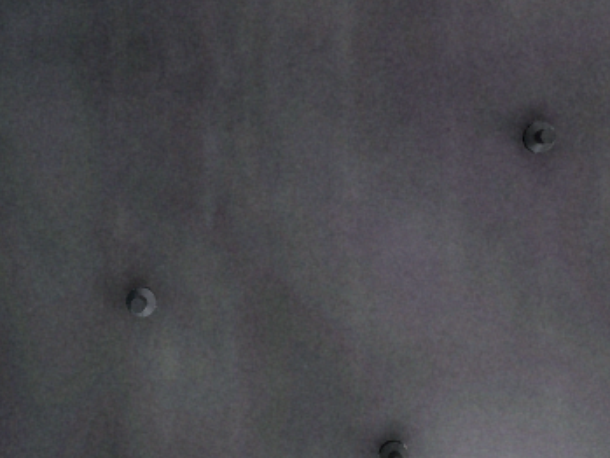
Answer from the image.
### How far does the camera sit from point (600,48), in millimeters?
About 220 millimeters

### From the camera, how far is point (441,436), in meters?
About 0.224 meters

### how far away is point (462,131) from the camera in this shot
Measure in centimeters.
About 21.9 centimeters

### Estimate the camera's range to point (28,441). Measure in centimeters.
About 21.7 centimeters

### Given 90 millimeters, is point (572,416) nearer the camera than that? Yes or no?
No

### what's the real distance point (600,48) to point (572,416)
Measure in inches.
About 4.0 inches

